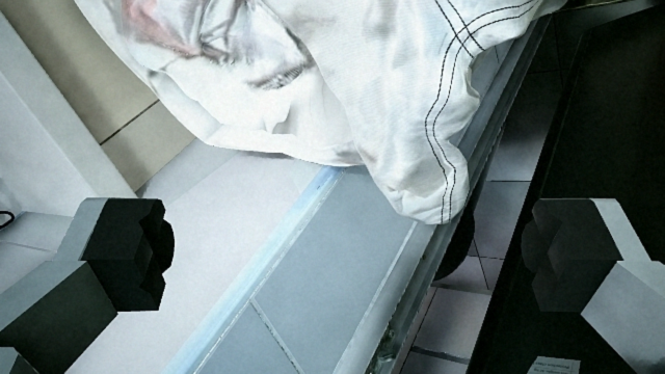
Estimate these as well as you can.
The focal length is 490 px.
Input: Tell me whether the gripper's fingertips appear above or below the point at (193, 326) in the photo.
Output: above
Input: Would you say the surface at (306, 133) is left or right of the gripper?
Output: left
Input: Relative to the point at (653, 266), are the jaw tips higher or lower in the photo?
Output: higher
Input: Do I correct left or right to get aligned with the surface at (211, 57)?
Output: left
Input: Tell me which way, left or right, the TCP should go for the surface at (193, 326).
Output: left
